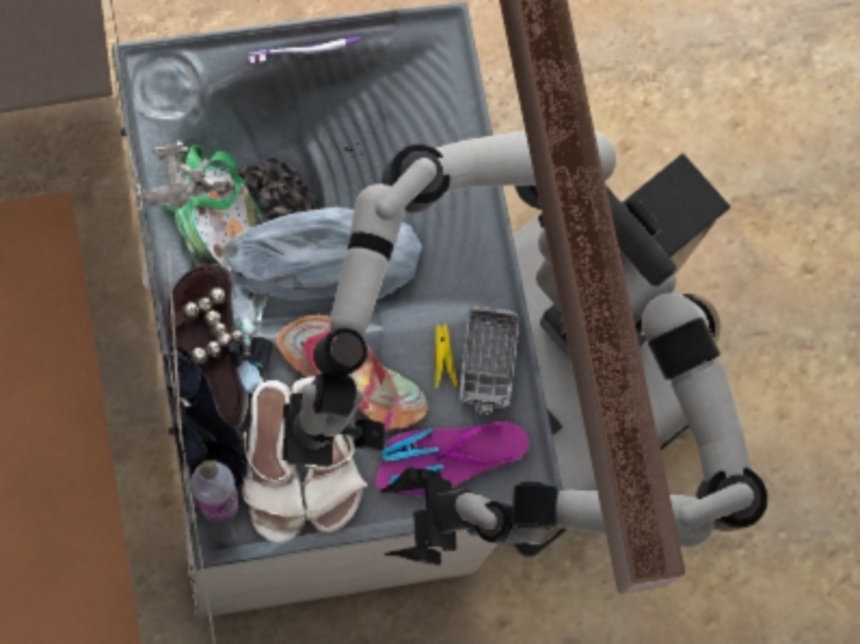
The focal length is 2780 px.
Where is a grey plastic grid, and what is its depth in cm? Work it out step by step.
Pixel: (485, 368)
Edges: (482, 412), (494, 309)
Span in pixels = sqrt((494 - 482)^2 + (412 - 309)^2) = 104 px
Physical span: about 16.6 cm
Distance = focal length * physical span / span in pixels = 2780 * 16.6 / 104 = 443.7 cm
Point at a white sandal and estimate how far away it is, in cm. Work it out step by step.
Pixel: (260, 489)
Edges: (260, 385), (278, 541)
Span in pixels = sqrt((278 - 260)^2 + (541 - 385)^2) = 157 px
Physical span: about 24.0 cm
Distance = focal length * physical span / span in pixels = 2780 * 24.0 / 157 = 425.0 cm
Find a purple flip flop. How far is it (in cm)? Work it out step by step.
Pixel: (511, 446)
Edges: (380, 464), (526, 449)
Span in pixels = sqrt((526 - 380)^2 + (464 - 449)^2) = 147 px
Physical span: about 22.7 cm
Distance = focal length * physical span / span in pixels = 2780 * 22.7 / 147 = 429.3 cm
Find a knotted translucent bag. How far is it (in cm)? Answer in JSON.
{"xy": [251, 299], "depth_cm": 444.2}
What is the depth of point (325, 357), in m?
3.869
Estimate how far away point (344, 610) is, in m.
5.243
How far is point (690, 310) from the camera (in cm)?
396.4
